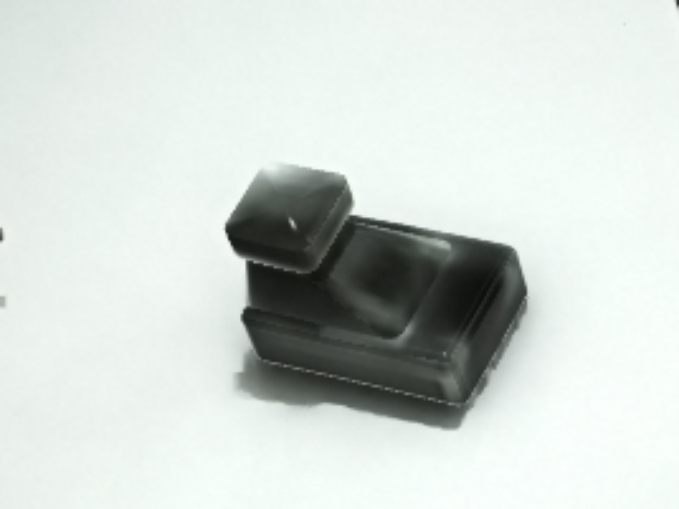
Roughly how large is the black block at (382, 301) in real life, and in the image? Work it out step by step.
Actual size ≈ 10.7 cm
Edges: (225, 235), (496, 349)
Size in pixels = √((496 − 225)² + (349 − 235)²) = 294 px
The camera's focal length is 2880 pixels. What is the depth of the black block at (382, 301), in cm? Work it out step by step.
Distance = focal length × actual size ÷ size in pixels = 2880 × 10.7 ÷ 294 = 104.8 cm
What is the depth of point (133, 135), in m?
1.17
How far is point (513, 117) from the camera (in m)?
1.15
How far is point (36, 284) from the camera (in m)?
1.12
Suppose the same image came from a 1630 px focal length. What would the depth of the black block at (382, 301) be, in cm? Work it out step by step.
Distance = focal length × actual size ÷ size in pixels = 1630 × 10.7 ÷ 294 = 59.3 cm
